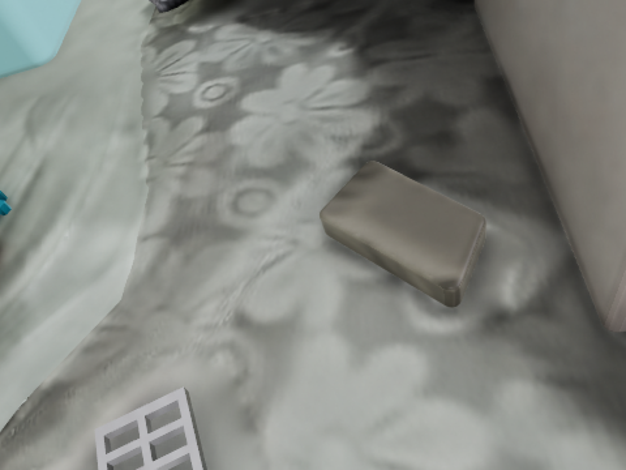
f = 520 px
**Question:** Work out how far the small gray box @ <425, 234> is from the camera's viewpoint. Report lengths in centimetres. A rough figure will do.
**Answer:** 20

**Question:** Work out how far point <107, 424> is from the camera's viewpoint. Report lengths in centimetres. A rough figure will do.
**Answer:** 19

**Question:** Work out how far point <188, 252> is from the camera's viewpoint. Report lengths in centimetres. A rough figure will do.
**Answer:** 25

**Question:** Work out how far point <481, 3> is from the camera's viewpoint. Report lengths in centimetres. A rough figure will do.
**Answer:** 29

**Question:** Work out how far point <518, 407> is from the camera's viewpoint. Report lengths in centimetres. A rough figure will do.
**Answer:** 17

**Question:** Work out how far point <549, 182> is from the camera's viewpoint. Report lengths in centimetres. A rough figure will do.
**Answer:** 21

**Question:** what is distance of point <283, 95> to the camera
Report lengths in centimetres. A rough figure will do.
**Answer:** 31

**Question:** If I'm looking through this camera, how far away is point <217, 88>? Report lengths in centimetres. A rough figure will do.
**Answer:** 33

